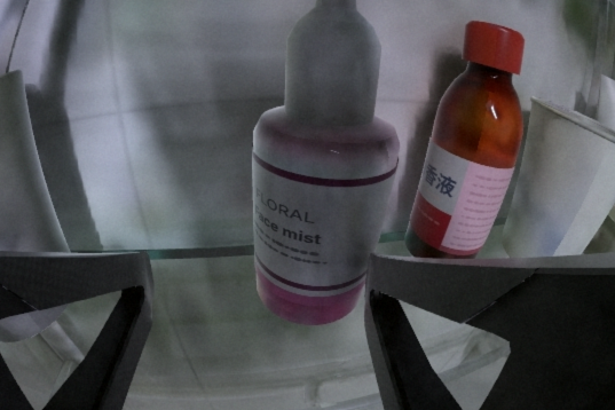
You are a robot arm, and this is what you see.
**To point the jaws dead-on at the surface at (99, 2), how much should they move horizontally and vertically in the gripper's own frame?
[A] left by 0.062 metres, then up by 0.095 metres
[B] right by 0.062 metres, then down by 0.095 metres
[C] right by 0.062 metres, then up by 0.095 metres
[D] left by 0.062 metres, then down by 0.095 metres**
A

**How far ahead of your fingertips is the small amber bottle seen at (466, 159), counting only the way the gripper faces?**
0.018 metres

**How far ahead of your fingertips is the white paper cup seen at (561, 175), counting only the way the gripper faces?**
0.010 metres

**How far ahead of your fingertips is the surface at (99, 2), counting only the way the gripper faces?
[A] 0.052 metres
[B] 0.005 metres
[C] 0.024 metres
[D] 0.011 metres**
C

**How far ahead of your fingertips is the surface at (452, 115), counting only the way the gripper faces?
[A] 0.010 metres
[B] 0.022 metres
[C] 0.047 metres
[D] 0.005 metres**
B

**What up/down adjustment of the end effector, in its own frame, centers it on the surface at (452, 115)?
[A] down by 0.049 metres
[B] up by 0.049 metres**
B

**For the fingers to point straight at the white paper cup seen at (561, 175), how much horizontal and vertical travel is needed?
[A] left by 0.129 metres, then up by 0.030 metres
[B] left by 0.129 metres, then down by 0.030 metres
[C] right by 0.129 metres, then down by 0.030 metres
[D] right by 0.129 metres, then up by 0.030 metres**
D

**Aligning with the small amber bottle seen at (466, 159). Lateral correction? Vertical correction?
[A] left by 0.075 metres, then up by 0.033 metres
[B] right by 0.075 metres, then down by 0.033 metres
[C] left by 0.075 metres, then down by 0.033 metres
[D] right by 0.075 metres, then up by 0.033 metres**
D

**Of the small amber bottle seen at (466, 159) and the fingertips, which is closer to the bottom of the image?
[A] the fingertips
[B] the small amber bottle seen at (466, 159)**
A

